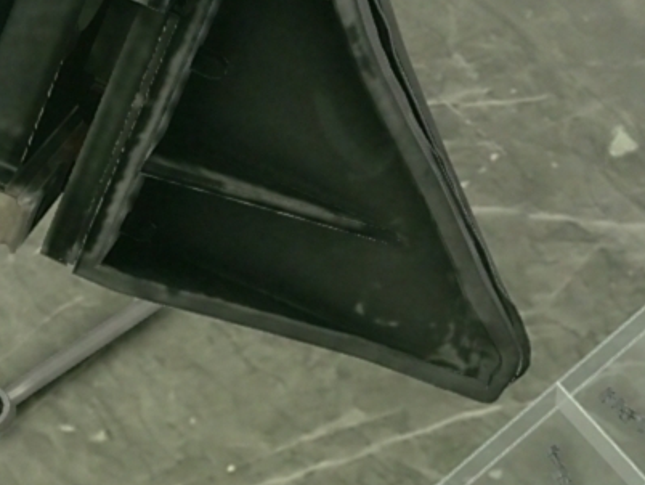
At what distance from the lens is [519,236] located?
0.759 meters

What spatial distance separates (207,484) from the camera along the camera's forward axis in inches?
29.16

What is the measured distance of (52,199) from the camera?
1.146 ft

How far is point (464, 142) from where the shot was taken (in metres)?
0.773

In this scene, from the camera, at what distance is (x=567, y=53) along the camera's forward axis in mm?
781

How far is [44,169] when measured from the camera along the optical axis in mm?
345

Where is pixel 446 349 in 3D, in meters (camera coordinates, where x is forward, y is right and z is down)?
(0.370, 0.023, 0.019)

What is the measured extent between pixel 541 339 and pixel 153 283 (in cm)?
41.1

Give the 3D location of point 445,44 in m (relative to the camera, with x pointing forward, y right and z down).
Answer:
(0.787, 0.047, -0.076)

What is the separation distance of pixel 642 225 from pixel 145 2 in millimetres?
457

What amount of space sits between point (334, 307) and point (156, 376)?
395 mm

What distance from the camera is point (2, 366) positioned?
0.763m

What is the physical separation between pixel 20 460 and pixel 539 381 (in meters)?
0.191

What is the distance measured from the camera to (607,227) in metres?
0.757

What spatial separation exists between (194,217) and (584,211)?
16.34 inches

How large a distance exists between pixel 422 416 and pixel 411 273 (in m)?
0.381

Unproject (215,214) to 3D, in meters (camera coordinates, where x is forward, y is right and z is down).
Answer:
(0.362, -0.019, -0.005)

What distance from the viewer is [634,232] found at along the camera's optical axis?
0.755 metres
